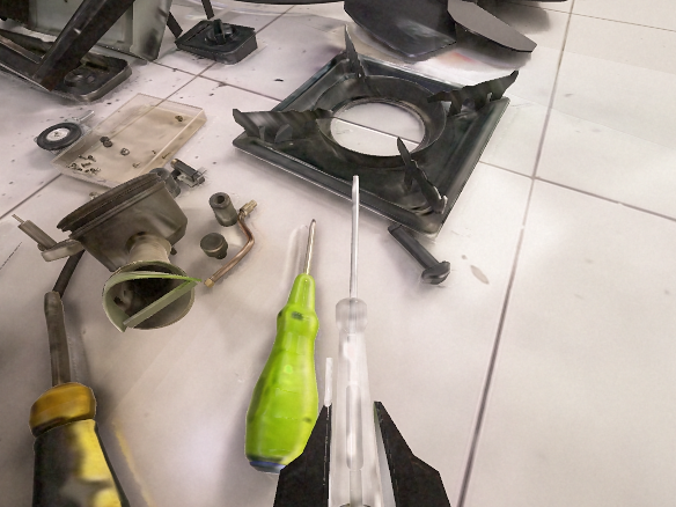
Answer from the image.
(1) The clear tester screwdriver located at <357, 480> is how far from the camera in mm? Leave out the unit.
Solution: 90
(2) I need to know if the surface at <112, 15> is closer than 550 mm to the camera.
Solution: yep
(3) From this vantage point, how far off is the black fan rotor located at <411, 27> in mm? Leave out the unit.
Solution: 414
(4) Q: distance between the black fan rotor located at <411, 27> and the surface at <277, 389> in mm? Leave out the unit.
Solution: 481
